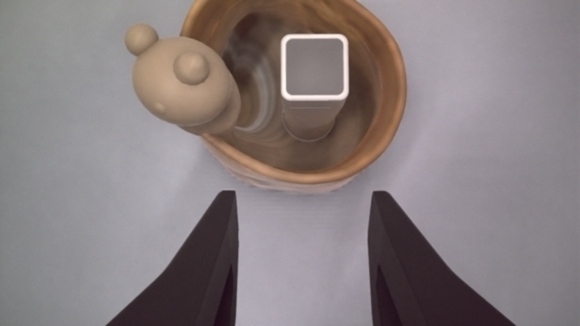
- Estimate the true distance between the spot at pixel <489, 115> and the white tube @ <315, 72>.
- I get 112 mm.
- Depth to the white tube @ <315, 72>, please.
- It's 203 mm away.
- Camera distance of the spot at pixel <64, 13>?
- Roughly 288 mm.
- Where along the depth axis is the spot at pixel <138, 32>, counting from the camera?
- The depth is 188 mm.
- Work out how far the spot at pixel <513, 52> is from the camera's viewpoint.
- I'd estimate 284 mm.
